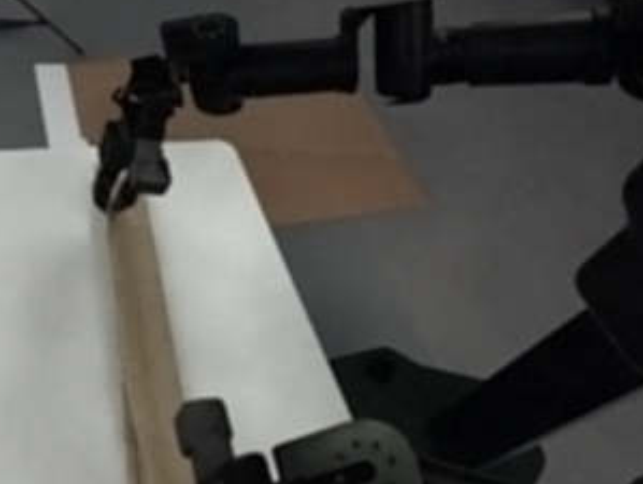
Query: Can you estimate how far the spot at (153, 106) is from the spot at (211, 291)? In cm, please.
Result: Straight line: 35 cm.
Query: Which one is more distant from the lens: the spot at (211, 291) or the spot at (459, 388)?
Result: Looks like the spot at (459, 388).
Query: Is the spot at (364, 332) out past 120 cm from the camera?
Result: yes
Query: Can you tell how far the spot at (153, 106) is from the camera? In cm, please.
Result: Maybe 67 cm.
Query: The spot at (205, 20) vs the spot at (523, 321): is the first one nearer the camera?
Result: yes
Query: depth of the spot at (33, 37)
In cm, please.
Result: 229 cm from the camera.
Query: Please give distance of the spot at (523, 321) from the spot at (364, 332). In cm, please.
Result: Just about 71 cm.
